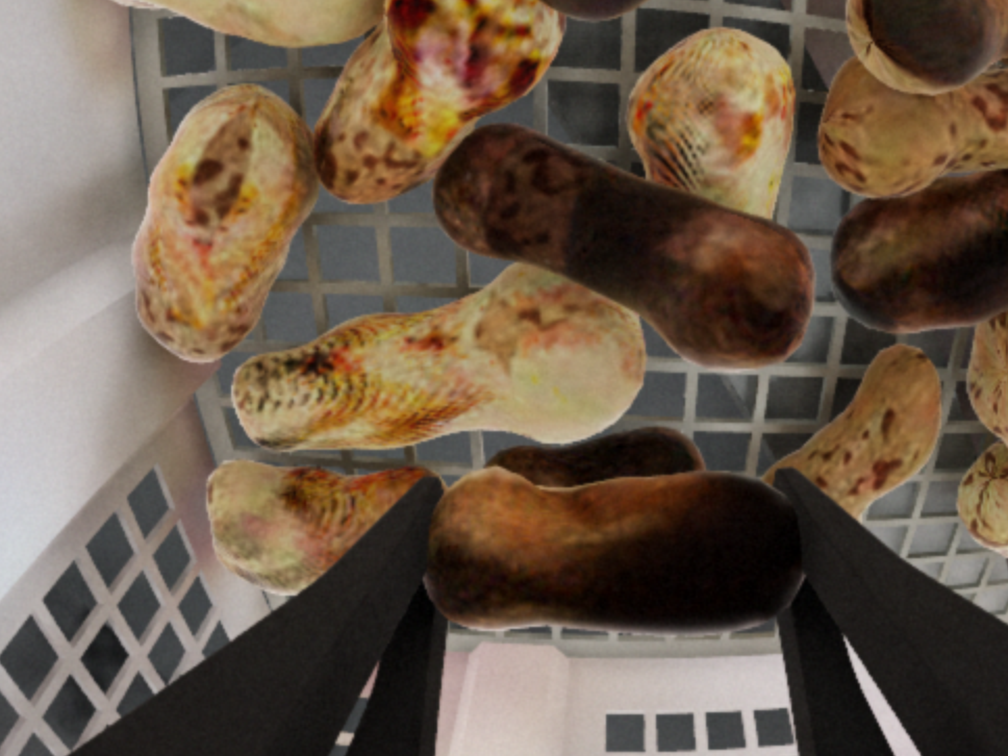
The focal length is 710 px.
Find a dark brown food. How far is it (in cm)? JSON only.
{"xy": [615, 544], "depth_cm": 9.2}
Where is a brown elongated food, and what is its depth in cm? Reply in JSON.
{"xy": [936, 1], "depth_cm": 8.5}
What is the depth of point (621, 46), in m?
0.134
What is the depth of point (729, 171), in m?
0.115
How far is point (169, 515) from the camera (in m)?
0.158
